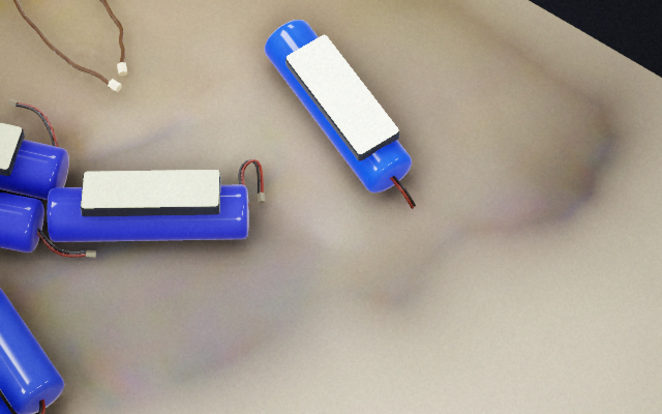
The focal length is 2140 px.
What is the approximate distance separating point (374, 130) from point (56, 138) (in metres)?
0.106

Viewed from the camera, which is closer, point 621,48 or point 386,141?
point 386,141

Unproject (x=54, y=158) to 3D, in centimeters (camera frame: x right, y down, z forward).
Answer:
(-8.9, -1.5, 68.8)

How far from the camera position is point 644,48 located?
973mm

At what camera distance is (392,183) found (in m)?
0.699

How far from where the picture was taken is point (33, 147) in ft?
2.266

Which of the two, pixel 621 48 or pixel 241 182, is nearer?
pixel 241 182

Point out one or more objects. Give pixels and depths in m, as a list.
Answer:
- blue battery [67,210]: 0.680 m

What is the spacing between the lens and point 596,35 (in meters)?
0.975

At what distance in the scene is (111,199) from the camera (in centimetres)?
67.7

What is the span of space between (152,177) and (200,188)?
0.64 inches

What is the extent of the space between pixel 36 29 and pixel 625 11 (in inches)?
13.67

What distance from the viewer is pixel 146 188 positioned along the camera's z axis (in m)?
0.680

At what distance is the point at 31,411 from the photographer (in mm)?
659

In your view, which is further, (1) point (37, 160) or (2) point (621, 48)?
(2) point (621, 48)

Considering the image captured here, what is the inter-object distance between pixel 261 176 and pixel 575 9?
32.0cm

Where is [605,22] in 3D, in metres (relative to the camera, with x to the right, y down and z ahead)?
(0.126, -0.084, 0.977)

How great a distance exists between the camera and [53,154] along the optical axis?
2.260 ft
